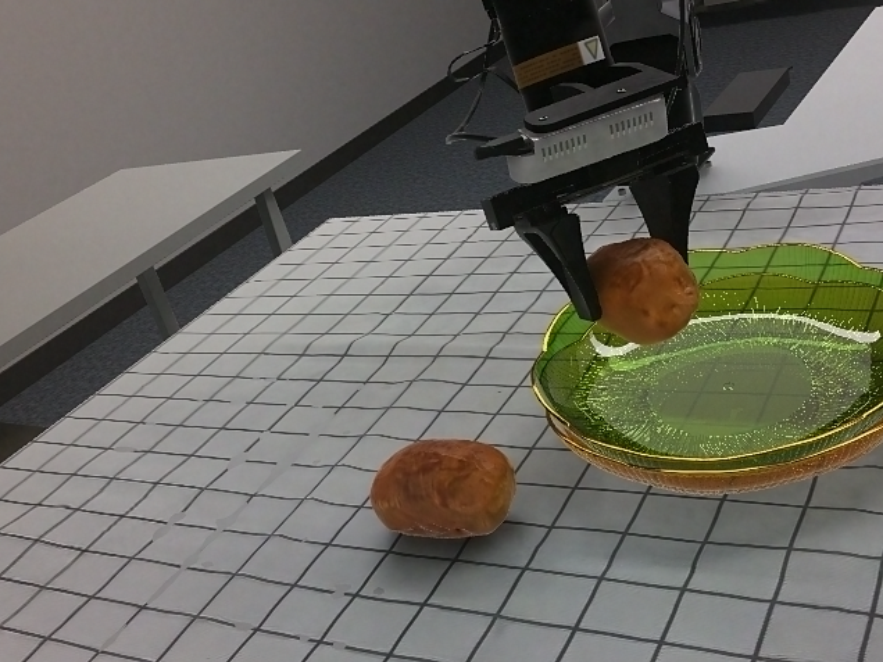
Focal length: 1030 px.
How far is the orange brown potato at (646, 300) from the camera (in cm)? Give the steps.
Real size ~ 6.7 cm
Opposite edges: (636, 237), (653, 345)
Size in the image = sqrt((653 - 636)**2 + (345 - 237)**2) = 109 px
Depth = focal length * real size / size in the image = 1030 * 6.7 / 109 = 63.3 cm
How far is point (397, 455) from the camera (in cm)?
62.9
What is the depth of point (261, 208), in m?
1.722
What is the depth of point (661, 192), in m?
0.627
